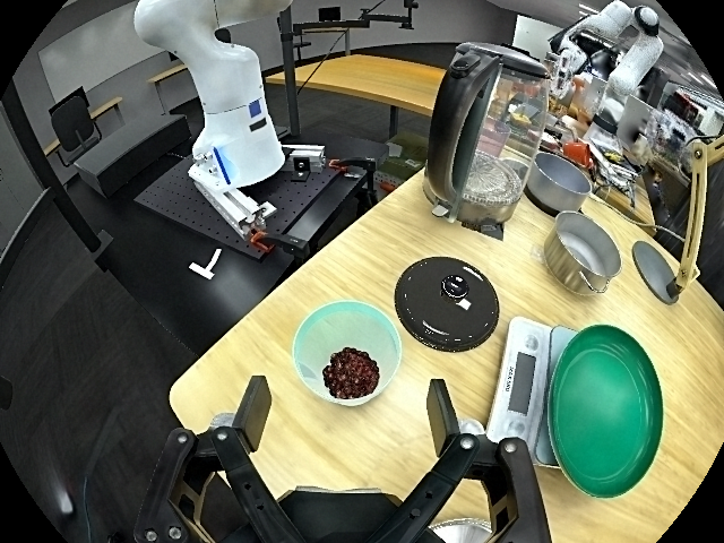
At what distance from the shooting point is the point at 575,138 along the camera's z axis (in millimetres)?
801

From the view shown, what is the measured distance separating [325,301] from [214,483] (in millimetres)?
1014

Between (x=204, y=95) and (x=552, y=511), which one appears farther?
(x=204, y=95)

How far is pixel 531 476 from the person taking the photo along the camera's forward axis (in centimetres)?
6.9

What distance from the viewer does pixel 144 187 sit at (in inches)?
22.22

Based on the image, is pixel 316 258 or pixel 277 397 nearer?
pixel 277 397

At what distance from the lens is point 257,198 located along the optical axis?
1.619 feet

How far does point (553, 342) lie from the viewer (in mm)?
233

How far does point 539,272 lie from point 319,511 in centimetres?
36.4

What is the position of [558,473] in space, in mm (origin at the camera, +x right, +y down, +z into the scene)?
(195, 200, 171)

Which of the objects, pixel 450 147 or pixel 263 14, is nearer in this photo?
pixel 450 147

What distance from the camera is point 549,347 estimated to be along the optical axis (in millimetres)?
233

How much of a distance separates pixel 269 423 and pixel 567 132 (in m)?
1.373

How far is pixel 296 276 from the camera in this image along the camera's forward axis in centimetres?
31.6

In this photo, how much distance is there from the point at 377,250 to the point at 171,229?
42.7 centimetres

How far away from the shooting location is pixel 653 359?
223 millimetres

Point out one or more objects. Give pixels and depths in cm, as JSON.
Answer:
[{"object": "silver pot", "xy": [593, 264], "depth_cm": 31.9}, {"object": "teal cup", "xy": [317, 339], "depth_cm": 21.8}, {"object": "green plate", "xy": [609, 403], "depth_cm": 18.2}, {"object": "desk lamp", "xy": [647, 258], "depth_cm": 32.1}, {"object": "glass kettle", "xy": [489, 97], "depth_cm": 22.6}]

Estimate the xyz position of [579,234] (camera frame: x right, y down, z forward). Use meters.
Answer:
(0.339, -0.057, 0.334)
